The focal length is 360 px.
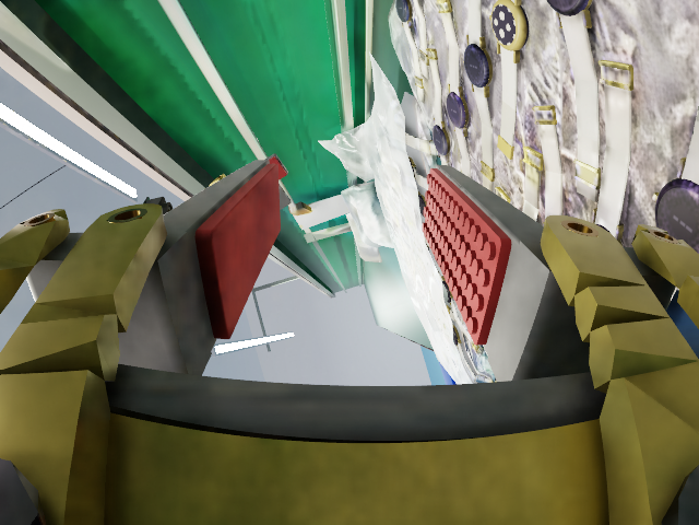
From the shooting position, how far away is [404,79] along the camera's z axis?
1.568ft

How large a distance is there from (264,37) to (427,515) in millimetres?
641

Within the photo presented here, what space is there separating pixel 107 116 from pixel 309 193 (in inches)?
32.87

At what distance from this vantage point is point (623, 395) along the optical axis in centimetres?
1.7

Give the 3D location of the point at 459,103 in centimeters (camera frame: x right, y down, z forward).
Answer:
(9.6, -13.9, 28.4)

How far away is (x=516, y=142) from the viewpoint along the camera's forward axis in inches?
9.18

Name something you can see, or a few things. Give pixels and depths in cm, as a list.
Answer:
- watch [554, 202]: 20.3 cm
- metal rail [338, 13]: 47.1 cm
- translucent plastic sheet [384, 142]: 57.6 cm

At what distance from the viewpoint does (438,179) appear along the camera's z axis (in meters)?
0.093

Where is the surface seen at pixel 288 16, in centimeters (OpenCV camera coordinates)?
(-9.7, -39.1, 47.5)

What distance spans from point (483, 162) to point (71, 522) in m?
0.329

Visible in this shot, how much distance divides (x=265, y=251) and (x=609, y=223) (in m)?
0.170

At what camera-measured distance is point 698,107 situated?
7.8 centimetres

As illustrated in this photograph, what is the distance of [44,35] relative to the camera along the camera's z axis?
27.1cm

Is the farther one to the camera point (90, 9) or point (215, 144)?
point (215, 144)

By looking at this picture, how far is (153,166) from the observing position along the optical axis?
668 mm

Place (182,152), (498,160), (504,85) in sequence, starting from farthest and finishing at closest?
(182,152) > (498,160) > (504,85)

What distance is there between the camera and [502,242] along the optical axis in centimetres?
5.3

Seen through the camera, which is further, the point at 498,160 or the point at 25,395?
the point at 498,160
